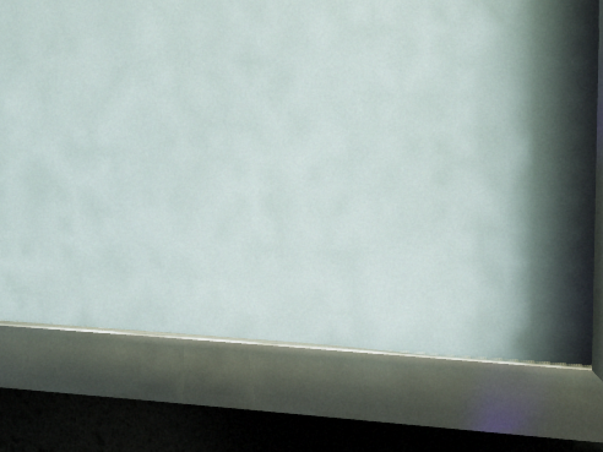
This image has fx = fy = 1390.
### Tell me the distance between the surface at (353, 260) and the surface at (257, 272).
(A) 4cm (B) 9cm
B

### What's the distance to the surface at (166, 278) from the camera position?
(A) 220cm (B) 131cm
B

### Looking at this photo, what's the depth of the surface at (476, 226)?
(A) 120cm (B) 78cm
A

### i need the depth for the surface at (324, 442)
(A) 129cm (B) 47cm (C) 78cm
A

### How far does the surface at (353, 260) lie from the point of view of this shot?
(A) 305cm (B) 195cm (C) 124cm
C

### I want to know how far the surface at (316, 335) is from the camera.
(A) 253cm (B) 127cm (C) 502cm
B

### Find the depth of the surface at (257, 272).
(A) 81cm (B) 51cm (C) 202cm (D) 128cm
D

